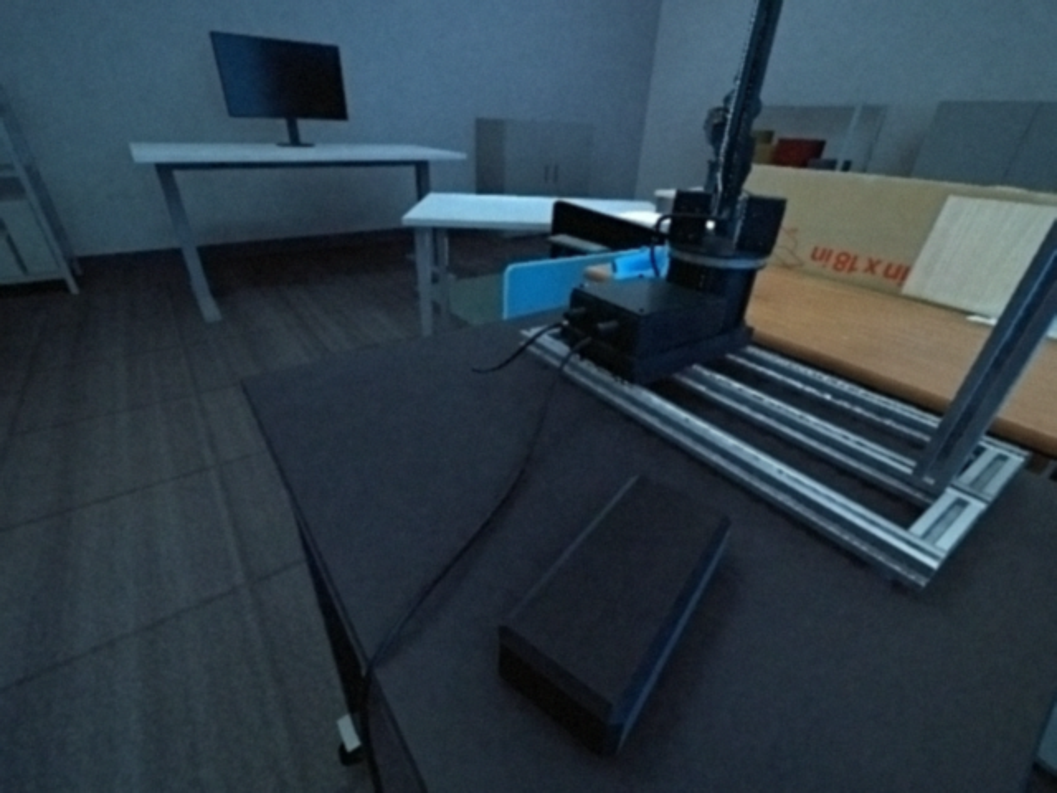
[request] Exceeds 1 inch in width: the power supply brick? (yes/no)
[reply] Yes.
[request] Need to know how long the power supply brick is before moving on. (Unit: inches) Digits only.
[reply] 5.3
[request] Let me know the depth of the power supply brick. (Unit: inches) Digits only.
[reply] 7.6
